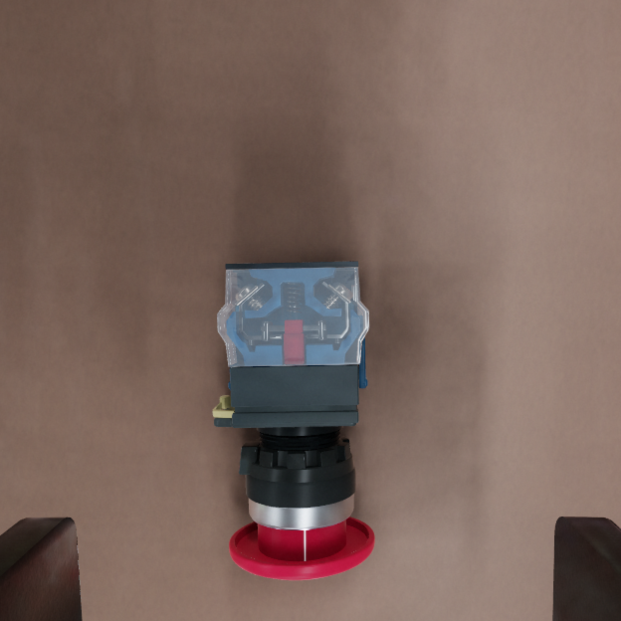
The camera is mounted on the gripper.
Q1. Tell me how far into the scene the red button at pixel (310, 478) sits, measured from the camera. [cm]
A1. Approx. 13.6 cm

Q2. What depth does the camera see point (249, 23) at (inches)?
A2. Approx. 6.4 in

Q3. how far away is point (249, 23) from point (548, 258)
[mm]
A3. Approx. 108 mm

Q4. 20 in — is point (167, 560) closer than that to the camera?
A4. Yes

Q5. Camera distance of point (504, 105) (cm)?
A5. Approx. 15.9 cm

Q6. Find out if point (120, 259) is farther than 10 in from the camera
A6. No

